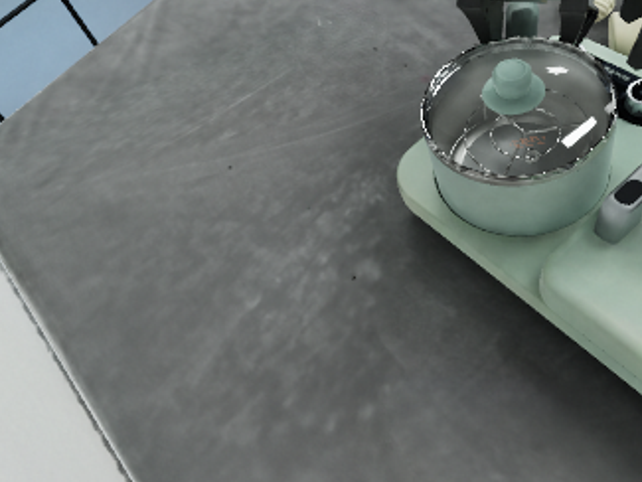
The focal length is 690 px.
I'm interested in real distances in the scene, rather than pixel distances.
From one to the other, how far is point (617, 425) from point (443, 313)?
6.46 inches

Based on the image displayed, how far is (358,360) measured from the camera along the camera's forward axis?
67.5 centimetres

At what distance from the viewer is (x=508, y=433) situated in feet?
2.007

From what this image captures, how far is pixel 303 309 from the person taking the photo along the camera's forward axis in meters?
0.716

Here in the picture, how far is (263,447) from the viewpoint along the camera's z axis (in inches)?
25.82

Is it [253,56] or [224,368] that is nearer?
[224,368]

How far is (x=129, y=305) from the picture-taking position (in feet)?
2.536

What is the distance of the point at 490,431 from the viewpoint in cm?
61.6

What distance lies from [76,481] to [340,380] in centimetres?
24.6

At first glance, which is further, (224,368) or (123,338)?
(123,338)

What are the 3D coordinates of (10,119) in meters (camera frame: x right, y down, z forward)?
(-0.475, -0.185, 1.003)

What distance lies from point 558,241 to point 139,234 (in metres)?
0.466

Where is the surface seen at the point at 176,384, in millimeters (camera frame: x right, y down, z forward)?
(-148, 142, 710)

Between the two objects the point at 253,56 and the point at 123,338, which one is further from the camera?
the point at 253,56

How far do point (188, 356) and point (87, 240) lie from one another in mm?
225

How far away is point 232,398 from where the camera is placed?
0.687m

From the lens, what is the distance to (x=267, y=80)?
900 mm
